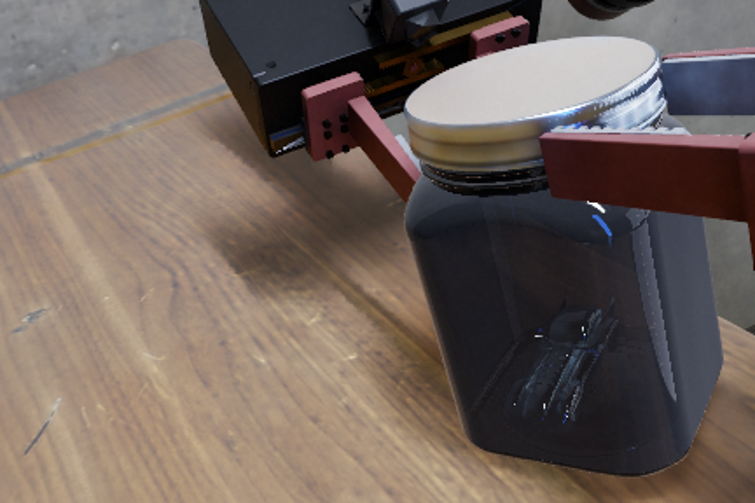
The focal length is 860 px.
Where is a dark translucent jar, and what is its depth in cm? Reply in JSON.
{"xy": [588, 294], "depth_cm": 26.0}
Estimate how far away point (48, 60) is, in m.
0.921
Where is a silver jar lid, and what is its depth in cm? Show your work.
Pixel: (518, 95)
Edge pixels: (409, 130), (663, 79)
Size in pixels = √((663 − 409)² + (130 − 79)²) = 259 px
Physical size ≈ 7.8 cm
Distance = focal length × physical size ÷ size in pixels = 860 × 7.8 ÷ 259 = 25.9 cm
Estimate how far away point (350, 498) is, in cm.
32.4
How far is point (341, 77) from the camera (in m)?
0.366
